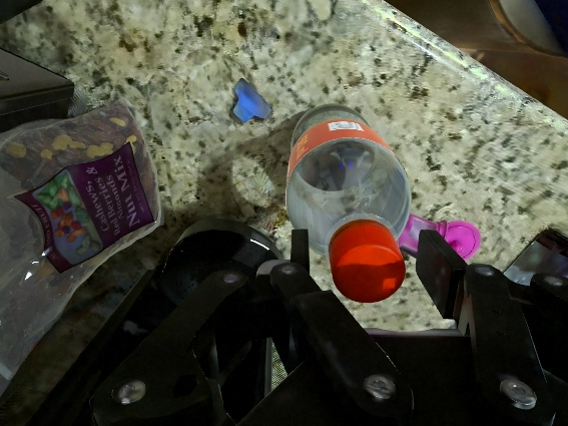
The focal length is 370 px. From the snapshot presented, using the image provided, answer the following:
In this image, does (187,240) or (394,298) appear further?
(394,298)

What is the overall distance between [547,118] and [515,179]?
60mm

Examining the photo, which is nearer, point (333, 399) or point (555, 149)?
point (333, 399)

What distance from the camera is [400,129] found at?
0.339 meters

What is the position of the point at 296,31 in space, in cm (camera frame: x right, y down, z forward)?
(1.0, -15.1, 30.8)

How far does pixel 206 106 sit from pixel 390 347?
29.5cm

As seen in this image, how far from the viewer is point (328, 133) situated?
0.215 metres

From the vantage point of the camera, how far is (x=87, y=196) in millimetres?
272

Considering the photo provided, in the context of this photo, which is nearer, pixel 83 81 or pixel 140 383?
pixel 140 383

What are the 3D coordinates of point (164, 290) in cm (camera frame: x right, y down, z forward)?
(-12.3, 7.9, 38.4)

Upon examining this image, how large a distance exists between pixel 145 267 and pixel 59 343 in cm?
17.1

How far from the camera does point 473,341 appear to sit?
3.35 inches

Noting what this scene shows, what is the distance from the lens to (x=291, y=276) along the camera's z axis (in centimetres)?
11.7

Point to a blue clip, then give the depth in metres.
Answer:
(253, 99), 0.326 metres

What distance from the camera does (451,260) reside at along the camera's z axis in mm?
131

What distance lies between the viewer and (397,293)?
416mm

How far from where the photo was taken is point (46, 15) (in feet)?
1.017

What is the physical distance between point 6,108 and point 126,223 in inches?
4.44

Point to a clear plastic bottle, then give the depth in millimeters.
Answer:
[327,192], 177 millimeters
